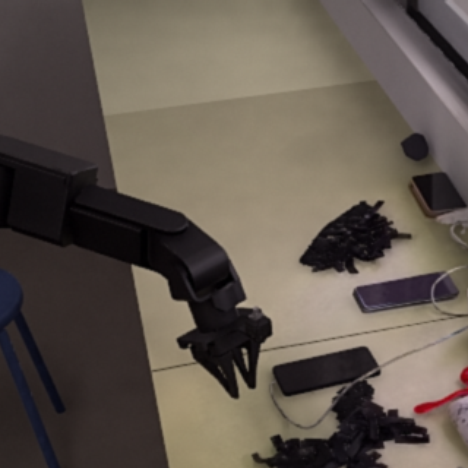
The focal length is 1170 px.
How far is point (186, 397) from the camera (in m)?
1.693
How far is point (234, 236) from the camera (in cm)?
208.4
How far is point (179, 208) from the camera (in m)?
2.179
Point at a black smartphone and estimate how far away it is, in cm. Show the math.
Position in the image: (307, 372)
Endpoints: (277, 381), (375, 360)
Size in the image = √((375 - 277)² + (381 - 360)²) = 100 px
Actual size ≈ 15.0 cm
Depth = focal length · actual size / size in the image = 1170 · 15.0 / 100 = 175.5 cm
